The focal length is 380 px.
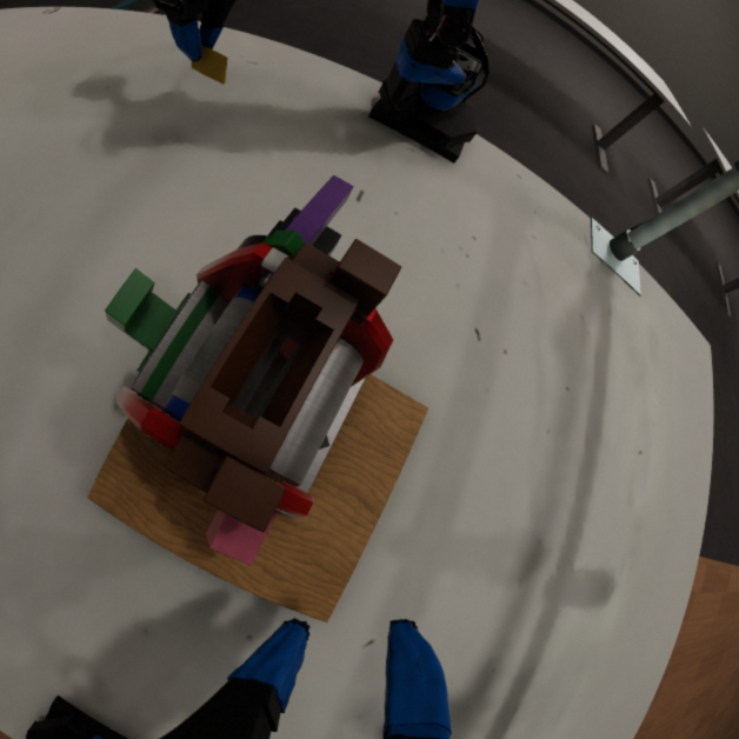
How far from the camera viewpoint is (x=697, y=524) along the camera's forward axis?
36.7 centimetres

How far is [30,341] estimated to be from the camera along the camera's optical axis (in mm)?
180

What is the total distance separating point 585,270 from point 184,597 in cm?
47.8

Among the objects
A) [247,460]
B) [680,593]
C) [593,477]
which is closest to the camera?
[247,460]

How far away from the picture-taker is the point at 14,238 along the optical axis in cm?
18.5

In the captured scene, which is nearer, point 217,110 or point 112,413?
point 112,413

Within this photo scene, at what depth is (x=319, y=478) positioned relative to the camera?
0.651ft

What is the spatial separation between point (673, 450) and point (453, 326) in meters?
0.37

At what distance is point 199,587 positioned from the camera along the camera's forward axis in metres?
0.19

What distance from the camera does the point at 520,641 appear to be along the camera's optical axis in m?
0.24

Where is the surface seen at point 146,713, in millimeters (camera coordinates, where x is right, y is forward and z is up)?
(-152, 145, -234)

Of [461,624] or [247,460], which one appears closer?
[247,460]

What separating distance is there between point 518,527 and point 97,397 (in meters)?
0.32

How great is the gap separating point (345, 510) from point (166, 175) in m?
0.28

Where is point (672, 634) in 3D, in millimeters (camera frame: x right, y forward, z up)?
(432, 313, -379)

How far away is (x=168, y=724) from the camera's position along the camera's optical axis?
14.7cm

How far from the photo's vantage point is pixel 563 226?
1.230 feet
